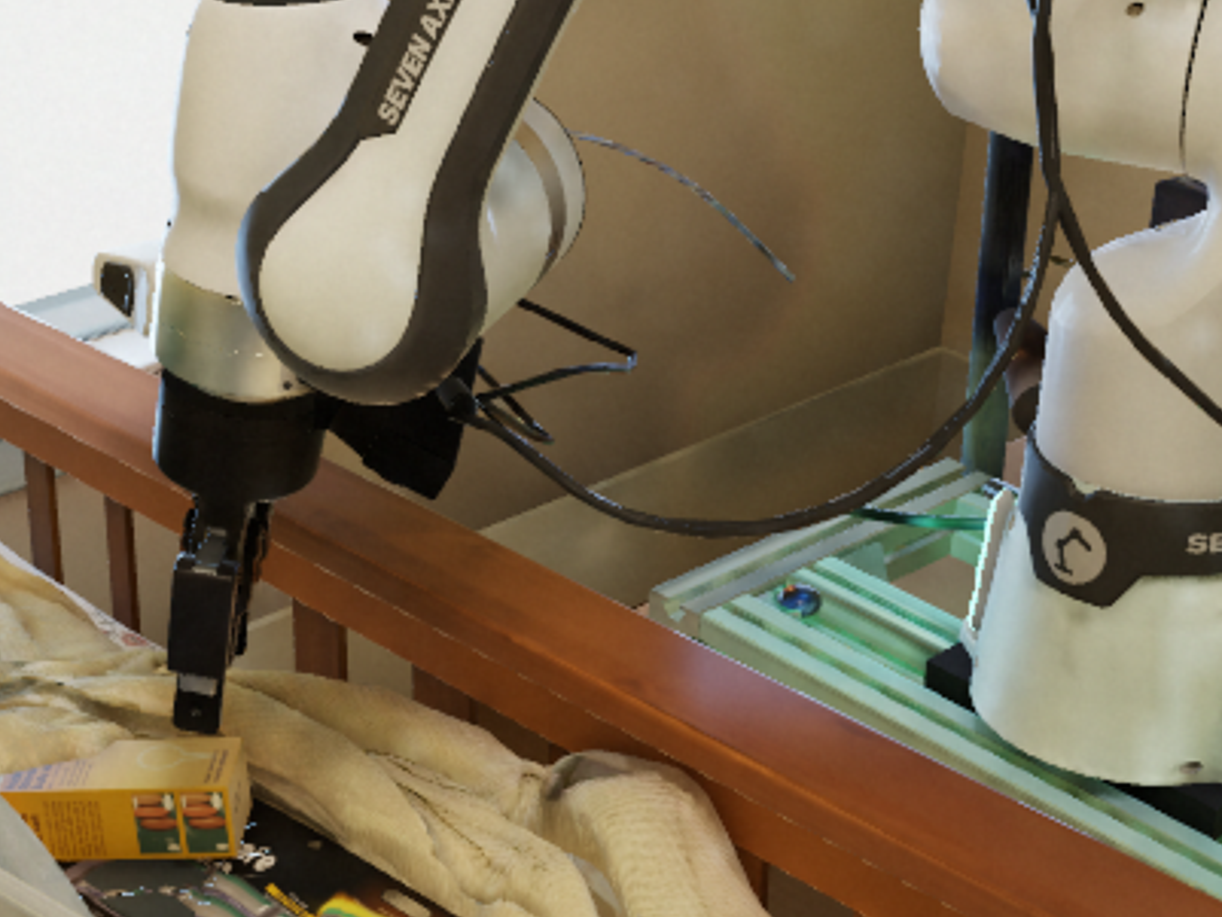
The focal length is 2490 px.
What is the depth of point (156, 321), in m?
1.088
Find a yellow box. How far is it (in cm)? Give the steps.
Pixel: (169, 790)
Endpoints: (119, 740), (121, 858)
Span in the image = sqrt((121 - 119)^2 + (858 - 740)^2) = 118 px
Physical span ≈ 6.0 cm
Depth = focal length * physical span / span in the image = 2490 * 6.0 / 118 = 126.6 cm
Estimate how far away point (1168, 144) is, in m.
1.059
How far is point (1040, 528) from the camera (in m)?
1.157
